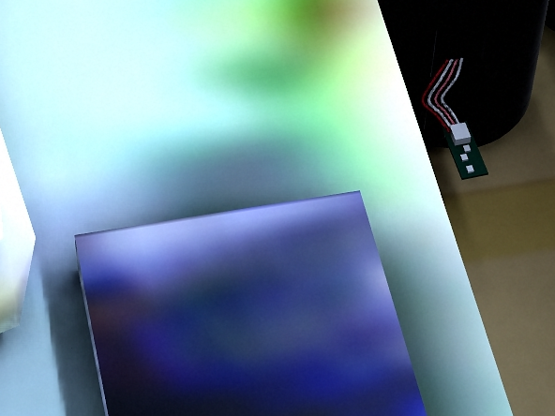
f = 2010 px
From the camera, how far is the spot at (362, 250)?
The spot at (362, 250) sits about 513 mm away.
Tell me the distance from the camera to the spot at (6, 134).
Roughly 552 mm from the viewpoint.
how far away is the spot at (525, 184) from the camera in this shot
Maybe 1042 mm.
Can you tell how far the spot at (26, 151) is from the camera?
Looks like 549 mm.
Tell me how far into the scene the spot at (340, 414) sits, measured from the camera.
Roughly 484 mm.
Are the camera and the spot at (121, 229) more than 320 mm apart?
Yes
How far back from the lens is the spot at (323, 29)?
Somewhere near 578 mm.
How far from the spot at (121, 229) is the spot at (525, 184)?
About 553 mm, straight-line.
